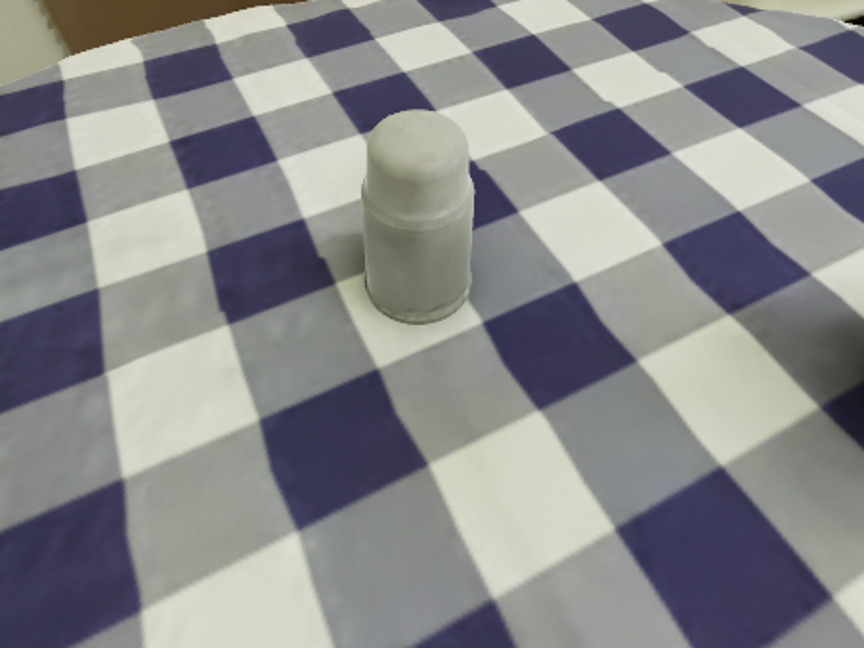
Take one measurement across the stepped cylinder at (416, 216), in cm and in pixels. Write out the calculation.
True size ≈ 3.4 cm
Edges: (363, 216), (471, 216)
Size in pixels = 471 - 363 = 108 px
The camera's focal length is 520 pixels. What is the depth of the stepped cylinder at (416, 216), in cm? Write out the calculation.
Distance from the camera = focal length * true size / size in pixels = 520 * 3.4 / 108 = 16.4 cm
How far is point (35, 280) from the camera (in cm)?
21.1
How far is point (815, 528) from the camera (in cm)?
15.3
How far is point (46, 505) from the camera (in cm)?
15.9
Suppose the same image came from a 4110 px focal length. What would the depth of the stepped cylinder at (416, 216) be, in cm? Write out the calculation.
Distance from the camera = focal length * true size / size in pixels = 4110 * 3.4 / 108 = 129.4 cm
